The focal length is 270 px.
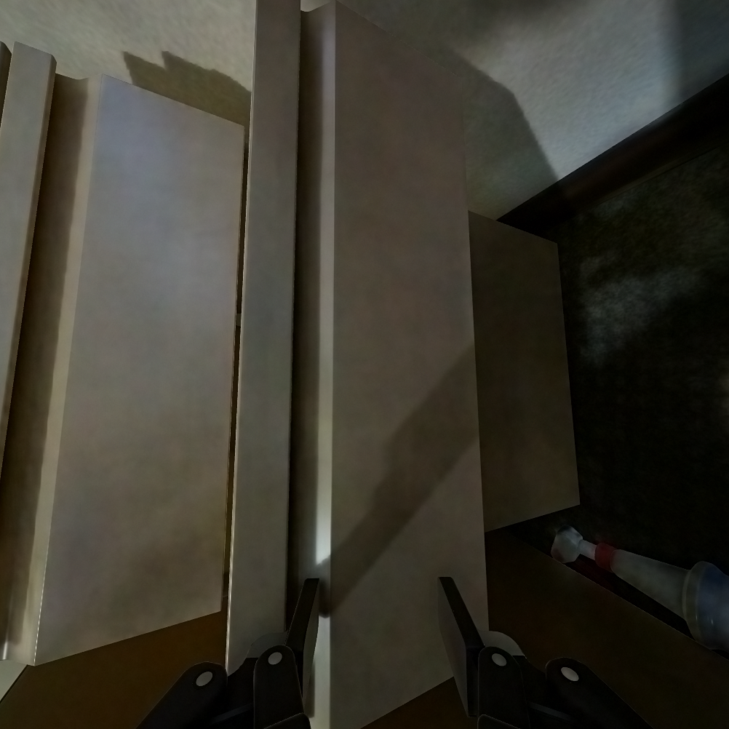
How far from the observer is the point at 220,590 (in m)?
0.195

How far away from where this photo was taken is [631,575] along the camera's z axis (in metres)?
0.350

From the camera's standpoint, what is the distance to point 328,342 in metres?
0.140

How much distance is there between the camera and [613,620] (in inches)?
12.48

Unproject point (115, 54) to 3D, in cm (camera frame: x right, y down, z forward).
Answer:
(-23.9, -29.6, 25.9)

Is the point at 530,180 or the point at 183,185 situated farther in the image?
the point at 530,180

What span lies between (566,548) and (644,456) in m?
0.178

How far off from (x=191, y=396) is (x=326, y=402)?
125 millimetres

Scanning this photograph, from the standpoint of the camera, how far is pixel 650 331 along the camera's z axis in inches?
15.30

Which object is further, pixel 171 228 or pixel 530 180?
pixel 530 180

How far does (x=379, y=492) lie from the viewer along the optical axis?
0.142 metres

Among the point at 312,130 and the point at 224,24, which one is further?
the point at 224,24

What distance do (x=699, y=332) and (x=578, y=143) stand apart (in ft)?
0.928

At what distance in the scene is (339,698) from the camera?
4.86 inches

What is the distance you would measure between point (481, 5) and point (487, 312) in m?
0.264

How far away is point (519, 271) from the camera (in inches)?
14.94

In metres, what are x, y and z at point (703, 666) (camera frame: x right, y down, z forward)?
(0.327, 0.292, 0.268)
